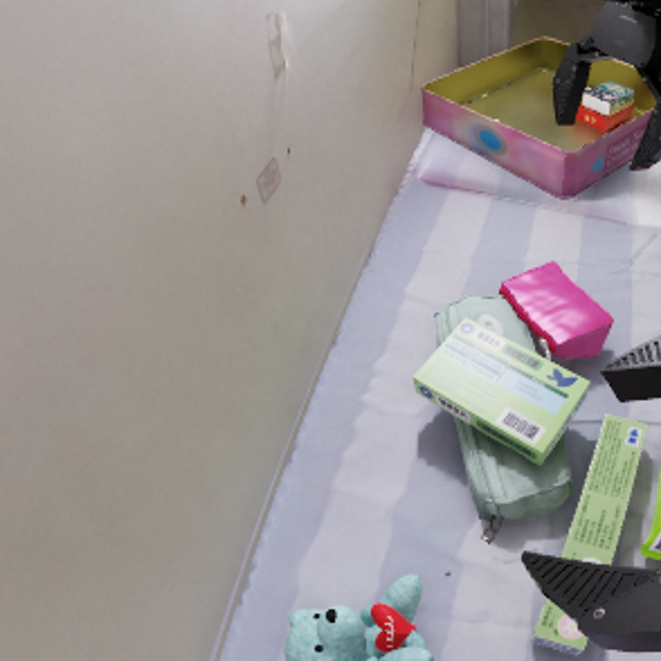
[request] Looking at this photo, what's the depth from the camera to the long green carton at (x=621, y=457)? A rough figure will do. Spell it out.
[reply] thirty-nine centimetres
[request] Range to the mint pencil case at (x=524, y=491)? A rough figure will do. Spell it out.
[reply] forty centimetres
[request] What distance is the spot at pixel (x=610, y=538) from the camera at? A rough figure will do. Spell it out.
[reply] thirty-five centimetres
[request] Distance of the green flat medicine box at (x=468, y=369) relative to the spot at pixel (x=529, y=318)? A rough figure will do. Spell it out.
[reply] nine centimetres
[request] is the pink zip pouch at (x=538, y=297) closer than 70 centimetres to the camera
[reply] yes
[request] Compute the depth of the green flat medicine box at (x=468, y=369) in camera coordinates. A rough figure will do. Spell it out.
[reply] forty-four centimetres
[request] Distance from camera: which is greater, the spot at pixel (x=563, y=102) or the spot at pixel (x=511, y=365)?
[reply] the spot at pixel (x=563, y=102)
